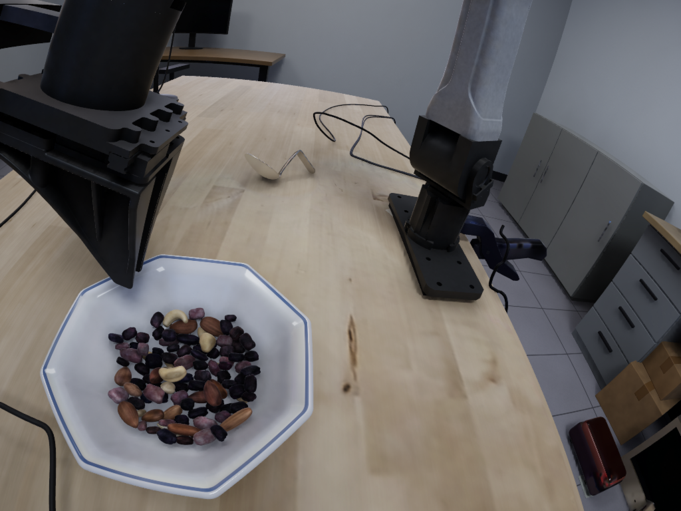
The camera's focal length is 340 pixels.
**Question:** Which sits in front relative to the camera, the dark red rounded box at <594, 448> or the point at <602, 339>?
**Answer:** dark red rounded box at <594, 448>

**Question:** Compute the depth of the silver spoon at <255, 164> in camera coordinates. In centimetres, please. Number only.
**Answer:** 44

**Question:** In the actual world, the point at <425, 375> is how far from the dark red rounded box at <594, 448>? In centimetres, please. Number only.
**Answer:** 119

**Question:** Between the point at <130, 165> and the point at <18, 176>, which is at greater depth?
**Answer:** point at <18, 176>

**Question:** The point at <353, 253> — depth? In centimetres, please. Number only.
**Answer:** 37

**Question:** Give the 3D distance separating the silver spoon at <255, 164> and the point at <213, 510>. In centimetres, please. Number only.
**Answer:** 40

